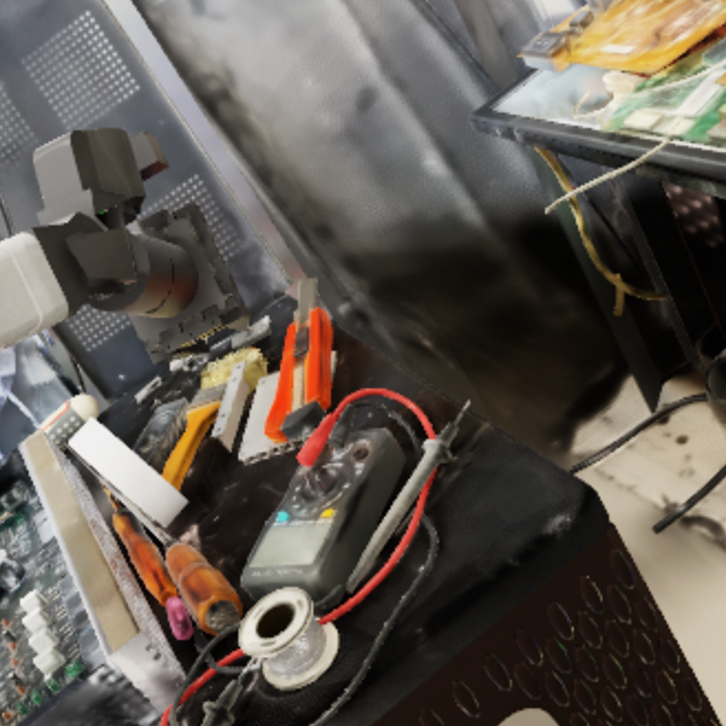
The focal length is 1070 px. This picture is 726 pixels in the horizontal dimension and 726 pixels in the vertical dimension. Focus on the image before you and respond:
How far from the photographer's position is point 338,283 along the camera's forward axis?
101.2 cm

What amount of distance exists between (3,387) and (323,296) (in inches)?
12.18

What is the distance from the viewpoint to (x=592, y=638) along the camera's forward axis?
23.40 inches

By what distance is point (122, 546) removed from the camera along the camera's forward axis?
2.455 feet

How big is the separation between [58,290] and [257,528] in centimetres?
19.8

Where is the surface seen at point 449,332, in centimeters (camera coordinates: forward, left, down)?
(104.5, -8.2, -2.9)

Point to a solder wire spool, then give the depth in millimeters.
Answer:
(265, 636), 568 millimeters

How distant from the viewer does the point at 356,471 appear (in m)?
0.632

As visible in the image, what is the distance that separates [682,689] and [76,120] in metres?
0.628

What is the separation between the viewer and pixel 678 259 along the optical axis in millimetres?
1126

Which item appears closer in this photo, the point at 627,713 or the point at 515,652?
the point at 515,652

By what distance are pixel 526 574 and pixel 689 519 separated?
0.531m

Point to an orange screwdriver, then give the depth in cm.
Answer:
[129,532], 72.2 cm

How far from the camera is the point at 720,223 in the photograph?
3.287ft

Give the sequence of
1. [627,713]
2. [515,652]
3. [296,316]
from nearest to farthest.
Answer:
[515,652] < [627,713] < [296,316]

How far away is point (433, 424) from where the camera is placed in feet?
2.232

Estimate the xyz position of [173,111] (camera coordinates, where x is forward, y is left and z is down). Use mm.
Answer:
(885, 158, -208)

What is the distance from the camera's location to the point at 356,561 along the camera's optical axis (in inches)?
23.76
